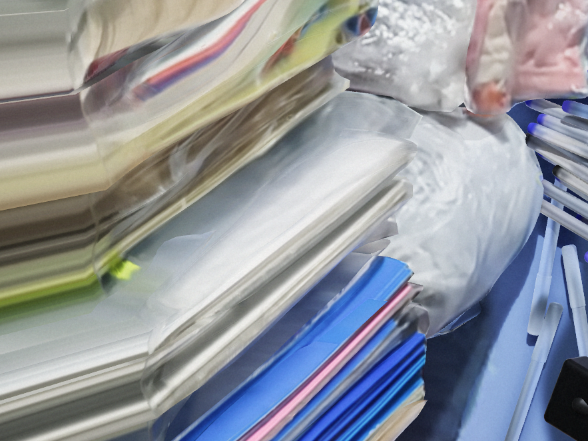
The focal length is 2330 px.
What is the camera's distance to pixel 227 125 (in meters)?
1.10

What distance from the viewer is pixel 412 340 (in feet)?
3.81

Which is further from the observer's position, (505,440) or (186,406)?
(505,440)

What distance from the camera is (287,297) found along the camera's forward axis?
1.08 meters

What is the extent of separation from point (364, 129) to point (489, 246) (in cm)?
36.3

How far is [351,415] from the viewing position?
3.645ft

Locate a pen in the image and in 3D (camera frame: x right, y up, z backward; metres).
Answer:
[541, 147], at (0.165, 0.049, -1.550)

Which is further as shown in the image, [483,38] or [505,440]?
[505,440]

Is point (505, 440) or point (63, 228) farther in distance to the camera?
point (505, 440)

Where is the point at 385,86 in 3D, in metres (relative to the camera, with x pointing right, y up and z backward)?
(0.056, 0.082, -1.438)

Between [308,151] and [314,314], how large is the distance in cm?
8.4

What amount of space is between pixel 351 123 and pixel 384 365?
124 mm

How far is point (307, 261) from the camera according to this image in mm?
1103

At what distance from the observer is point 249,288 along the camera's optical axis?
41.45 inches

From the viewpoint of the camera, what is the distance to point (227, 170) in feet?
3.63

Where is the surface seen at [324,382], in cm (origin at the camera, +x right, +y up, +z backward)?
(1.4, -7.6, -110.0)

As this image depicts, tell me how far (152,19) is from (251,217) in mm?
113

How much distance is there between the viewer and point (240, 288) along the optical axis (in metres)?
1.05
